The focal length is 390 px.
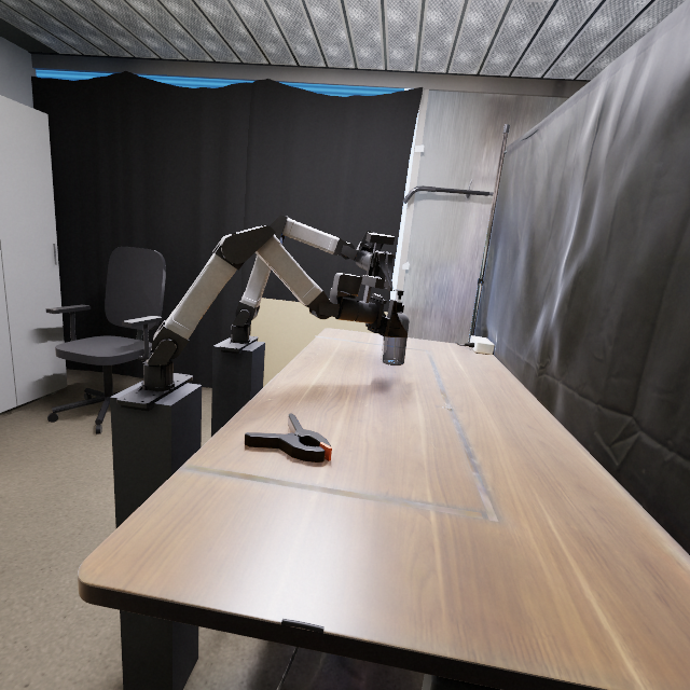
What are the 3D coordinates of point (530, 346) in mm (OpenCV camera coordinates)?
(575, 5, 1208)

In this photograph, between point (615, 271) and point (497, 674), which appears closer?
point (497, 674)

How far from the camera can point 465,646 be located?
1.220ft

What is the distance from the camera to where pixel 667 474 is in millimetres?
626

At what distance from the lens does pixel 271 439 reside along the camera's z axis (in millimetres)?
692

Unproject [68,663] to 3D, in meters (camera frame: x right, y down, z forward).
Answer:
(-0.796, 0.918, 1.125)

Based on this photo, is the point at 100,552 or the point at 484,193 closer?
the point at 100,552

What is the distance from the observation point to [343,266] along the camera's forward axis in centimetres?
289.1

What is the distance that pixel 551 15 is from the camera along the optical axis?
1879mm

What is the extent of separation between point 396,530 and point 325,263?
8.375 feet

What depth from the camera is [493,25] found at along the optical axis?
78.71 inches

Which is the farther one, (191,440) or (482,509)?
(191,440)

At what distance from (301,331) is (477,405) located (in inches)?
83.82

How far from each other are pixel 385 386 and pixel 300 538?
0.637 metres

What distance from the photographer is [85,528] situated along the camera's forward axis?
163.2cm

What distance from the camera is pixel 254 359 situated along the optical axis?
4.457 ft

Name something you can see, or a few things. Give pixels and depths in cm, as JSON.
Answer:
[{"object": "big clip", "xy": [305, 442], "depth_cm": 71.1}, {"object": "soap dispenser", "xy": [391, 352], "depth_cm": 109.5}]

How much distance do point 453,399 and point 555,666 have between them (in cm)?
70.3
